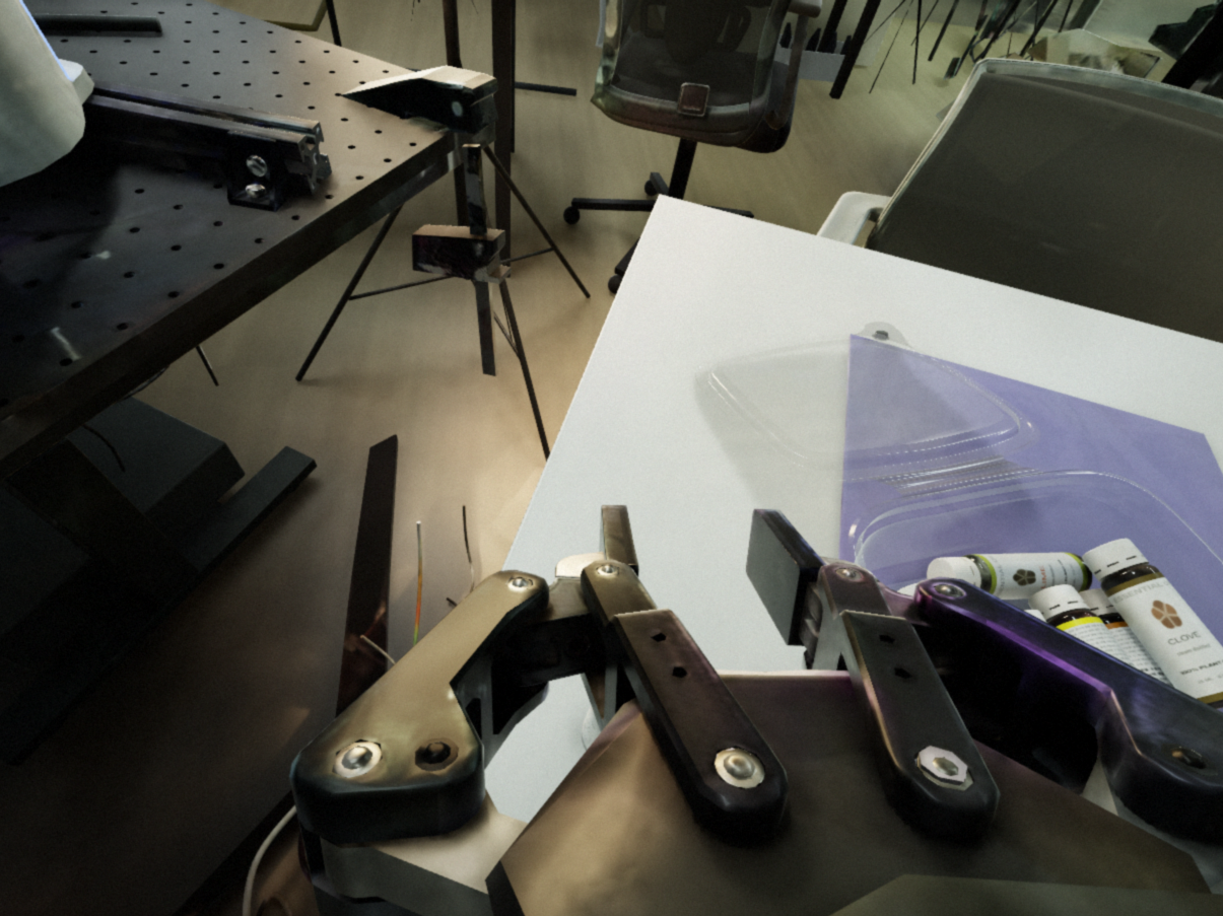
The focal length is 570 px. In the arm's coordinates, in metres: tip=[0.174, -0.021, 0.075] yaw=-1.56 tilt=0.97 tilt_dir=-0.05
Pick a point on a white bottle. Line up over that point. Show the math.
White bottle: at (1213, 668)
Where the gripper would land: (621, 664)
Gap right in the image: about 0.250 m
Gap up in the image: about -0.008 m
Image right, in the arm's axes = (cos(yaw), sin(yaw)) = (cos(-1.56), sin(-1.56)) = (0.011, -1.000)
Image up, in the arm's axes = (-sin(yaw), cos(yaw)) = (1.000, 0.011)
Move = gap right * image right + gap up * image up = 0.250 * (0.011, -1.000) + (-0.008) * (1.000, 0.011) = (-0.005, -0.250) m
Goal = tip + move = (0.174, -0.021) + (-0.005, -0.250) = (0.169, -0.271) m
Distance to move = sqrt((-0.005)^2 + (-0.250)^2) = 0.250 m
Lined up before moving (within 0.02 m)? 0.250 >= 0.02, so no
